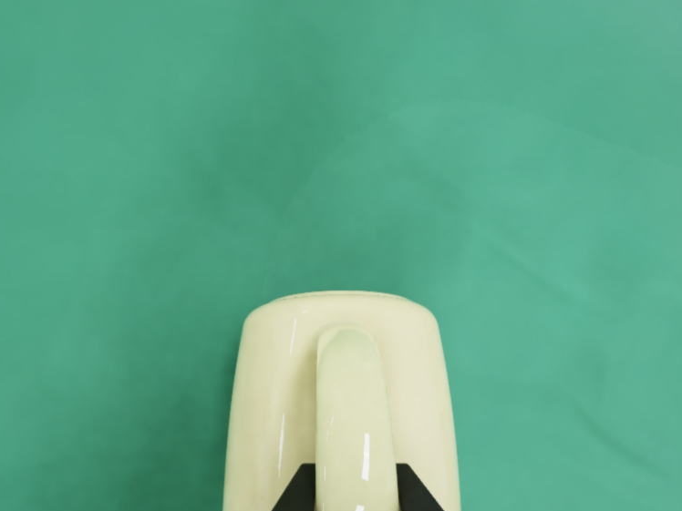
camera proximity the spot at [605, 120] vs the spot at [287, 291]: the spot at [287, 291]
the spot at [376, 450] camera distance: 6 centimeters
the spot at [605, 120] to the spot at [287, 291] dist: 27 centimeters
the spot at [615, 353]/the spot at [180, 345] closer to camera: the spot at [180, 345]
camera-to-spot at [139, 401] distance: 17 centimeters
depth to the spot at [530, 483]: 21 centimeters
